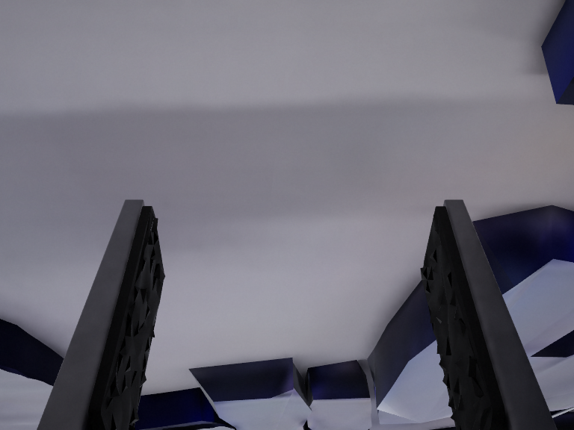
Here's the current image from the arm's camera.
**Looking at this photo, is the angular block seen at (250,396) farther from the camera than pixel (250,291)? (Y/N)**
Y.

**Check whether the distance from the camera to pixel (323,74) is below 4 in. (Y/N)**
N.

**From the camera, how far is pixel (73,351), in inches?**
4.3 in.

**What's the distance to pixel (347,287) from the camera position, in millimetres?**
329 mm.

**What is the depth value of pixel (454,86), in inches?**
7.6 in.

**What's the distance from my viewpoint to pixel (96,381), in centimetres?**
10.5 cm.

